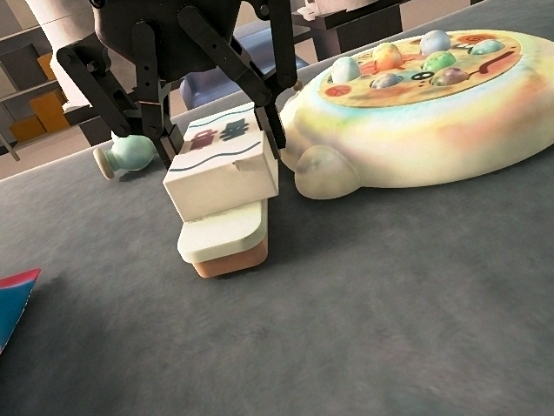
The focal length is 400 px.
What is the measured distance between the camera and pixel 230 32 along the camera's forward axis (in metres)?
0.22

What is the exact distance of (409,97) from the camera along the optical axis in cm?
24.6

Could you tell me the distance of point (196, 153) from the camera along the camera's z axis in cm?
24.9

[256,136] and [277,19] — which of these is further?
[256,136]

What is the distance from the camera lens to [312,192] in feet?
0.88

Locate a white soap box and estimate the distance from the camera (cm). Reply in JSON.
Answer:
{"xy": [203, 177], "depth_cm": 22.8}

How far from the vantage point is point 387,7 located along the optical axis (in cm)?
75.9

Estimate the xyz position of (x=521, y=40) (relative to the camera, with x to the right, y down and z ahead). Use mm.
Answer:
(171, -117, 268)

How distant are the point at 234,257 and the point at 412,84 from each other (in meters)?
0.16

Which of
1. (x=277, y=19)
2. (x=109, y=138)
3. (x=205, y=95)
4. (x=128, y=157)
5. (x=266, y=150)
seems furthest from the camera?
(x=205, y=95)

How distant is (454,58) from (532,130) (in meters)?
0.08

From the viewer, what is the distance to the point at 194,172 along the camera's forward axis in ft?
0.74

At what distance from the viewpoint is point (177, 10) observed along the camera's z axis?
21.0cm

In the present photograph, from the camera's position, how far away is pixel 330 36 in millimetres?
781

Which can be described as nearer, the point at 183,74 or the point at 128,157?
the point at 183,74

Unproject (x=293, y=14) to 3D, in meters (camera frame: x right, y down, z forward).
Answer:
(0.037, -0.439, 0.878)

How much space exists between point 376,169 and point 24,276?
255mm

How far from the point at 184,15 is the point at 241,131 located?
78 millimetres
